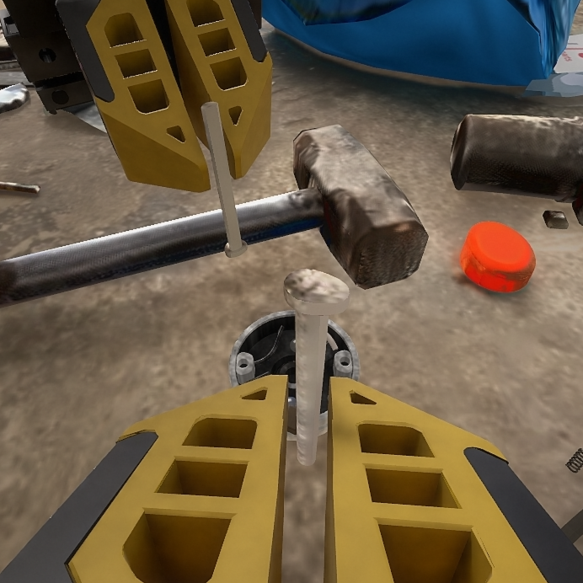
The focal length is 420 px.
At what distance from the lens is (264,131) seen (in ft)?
0.514

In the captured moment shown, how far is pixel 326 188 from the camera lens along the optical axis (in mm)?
238

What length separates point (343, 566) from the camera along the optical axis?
43 millimetres

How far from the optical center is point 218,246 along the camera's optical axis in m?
0.237

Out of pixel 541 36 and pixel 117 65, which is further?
pixel 541 36

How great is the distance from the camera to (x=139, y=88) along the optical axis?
13.1cm

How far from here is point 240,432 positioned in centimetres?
7.5

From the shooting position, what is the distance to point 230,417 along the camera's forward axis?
0.073m

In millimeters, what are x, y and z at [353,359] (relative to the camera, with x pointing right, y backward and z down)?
(26, -175, 28)

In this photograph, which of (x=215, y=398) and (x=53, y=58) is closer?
(x=215, y=398)

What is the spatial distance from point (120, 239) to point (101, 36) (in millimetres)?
115

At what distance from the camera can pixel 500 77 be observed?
1.245 ft

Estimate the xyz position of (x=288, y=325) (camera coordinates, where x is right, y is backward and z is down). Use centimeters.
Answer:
(-0.1, -19.6, 1.6)

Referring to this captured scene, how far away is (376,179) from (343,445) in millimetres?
195

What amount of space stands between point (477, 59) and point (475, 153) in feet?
0.516

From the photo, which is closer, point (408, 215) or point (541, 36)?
point (408, 215)

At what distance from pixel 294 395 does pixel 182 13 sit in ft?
0.486
